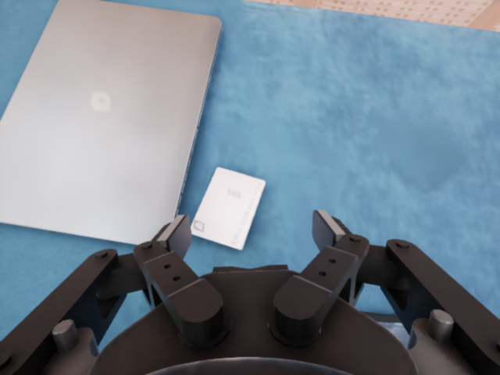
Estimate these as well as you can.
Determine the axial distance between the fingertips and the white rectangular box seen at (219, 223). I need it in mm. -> Depth-wise, along the approach, the white rectangular box seen at (219, 223) lies in front of the fingers by 50 millimeters.
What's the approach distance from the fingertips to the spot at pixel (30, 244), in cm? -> The approach-axis offset between the TCP and the spot at pixel (30, 244) is 5.2 centimeters.
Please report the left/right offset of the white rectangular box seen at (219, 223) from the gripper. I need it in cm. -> Lining my fingers up with the white rectangular box seen at (219, 223) takes a sideways move of 3.2 centimeters to the left.
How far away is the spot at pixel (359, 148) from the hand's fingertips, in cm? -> Right now, the spot at pixel (359, 148) is 17.6 centimeters from the gripper tips.
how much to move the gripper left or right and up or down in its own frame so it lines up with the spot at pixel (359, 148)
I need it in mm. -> To center the spot at pixel (359, 148) on the tool axis, the gripper moves 128 millimeters to the right and 42 millimeters up.
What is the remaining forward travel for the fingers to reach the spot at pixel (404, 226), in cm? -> Along the gripper's pointing direction, the spot at pixel (404, 226) lies ahead of the fingertips by 7.0 centimeters.
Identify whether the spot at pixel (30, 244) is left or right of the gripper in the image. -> With respect to the fingers, the spot at pixel (30, 244) is located on the left.
